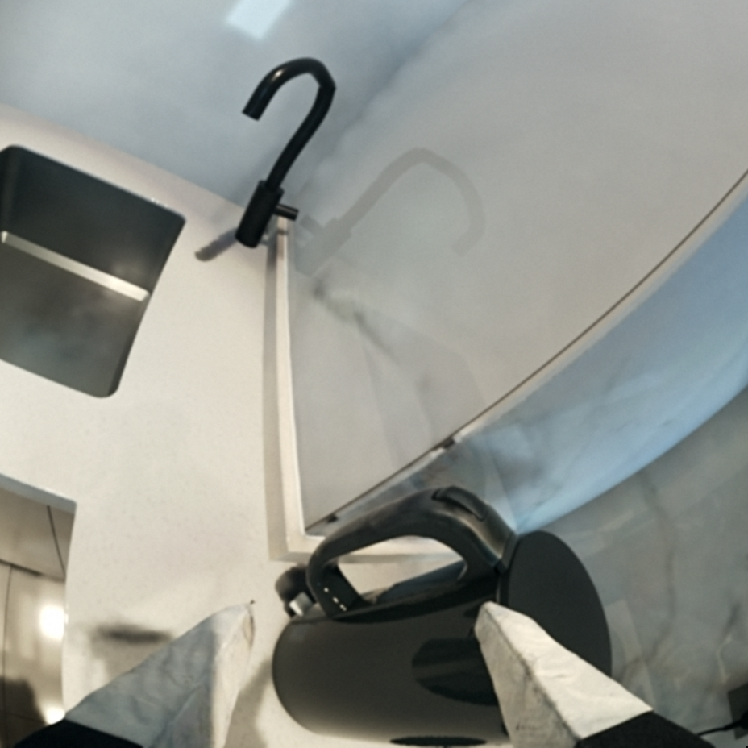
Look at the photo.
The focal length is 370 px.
Q: How far is the spot at pixel (104, 675) laterally from where the fingertips are?
A: 17.9cm right B: 17.9cm left
A: B: 17.9cm left
Q: Quick sanity check: is the spot at pixel (137, 352) closer than 81cm to the end effector tips?
A: No B: Yes
A: B: Yes
Q: Looking at the image, does the spot at pixel (441, 728) sit to the right of the end effector?
A: No B: Yes
A: B: Yes
Q: Looking through the gripper camera, what's the vertical distance between the gripper's aim line and the spot at pixel (104, 675)?
A: 14.5cm down B: 14.5cm up
A: A: 14.5cm down
Q: please estimate depth for the spot at pixel (104, 675)
A: 14.9cm B: 24.1cm C: 38.8cm D: 62.7cm
A: A: 14.9cm
